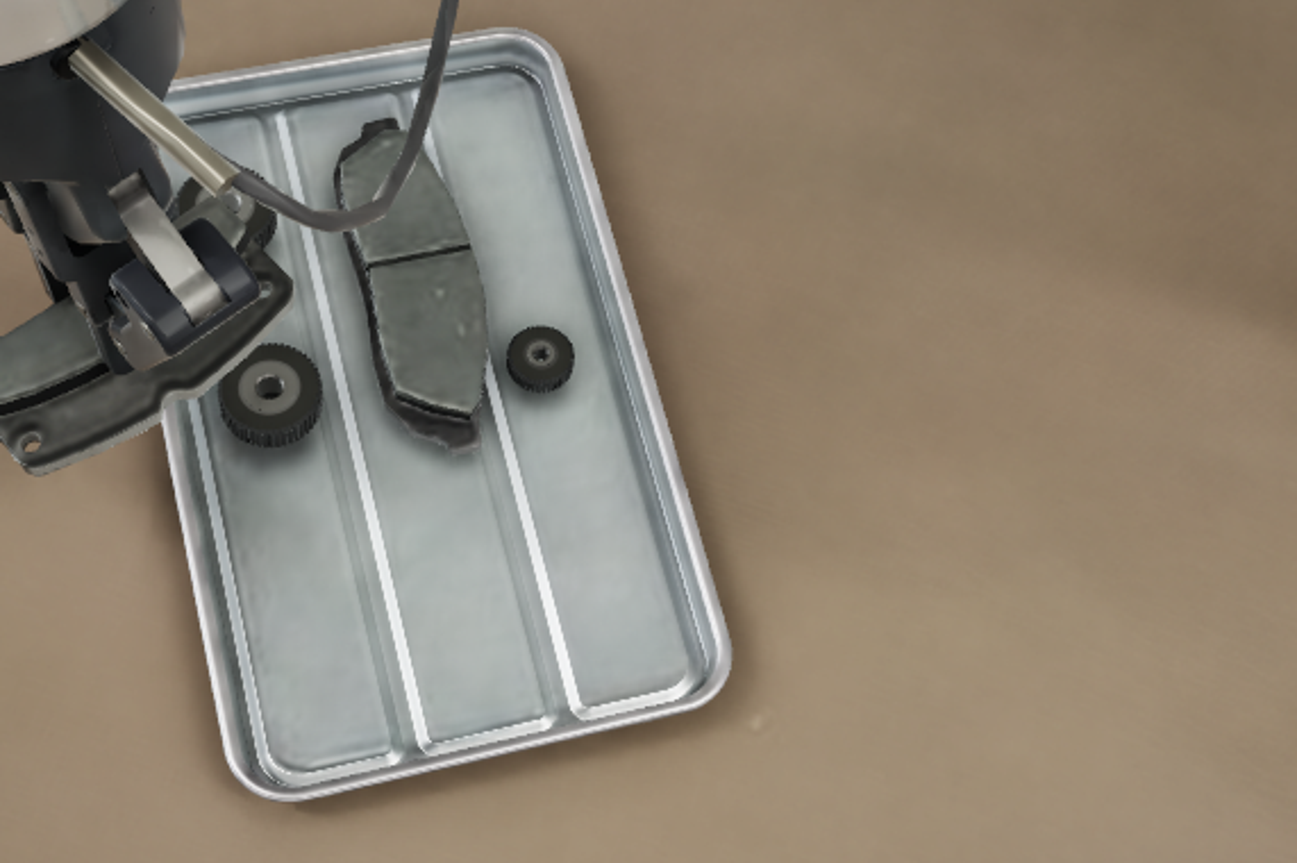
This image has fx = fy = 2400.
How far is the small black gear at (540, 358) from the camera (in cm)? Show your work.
Actual size ≈ 2.2 cm
Edge pixels: (540, 325), (540, 392)
Size in pixels = 392 - 325 = 67 px
Depth = focal length × actual size / size in pixels = 2400 × 2.2 / 67 = 78.8 cm
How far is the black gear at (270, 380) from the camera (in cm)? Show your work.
Actual size ≈ 3.2 cm
Edge pixels: (270, 343), (270, 447)
Size in pixels = 447 - 343 = 104 px
Depth = focal length × actual size / size in pixels = 2400 × 3.2 / 104 = 73.8 cm
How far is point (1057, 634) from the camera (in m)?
0.72
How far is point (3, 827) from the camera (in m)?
0.66
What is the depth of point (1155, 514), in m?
0.74
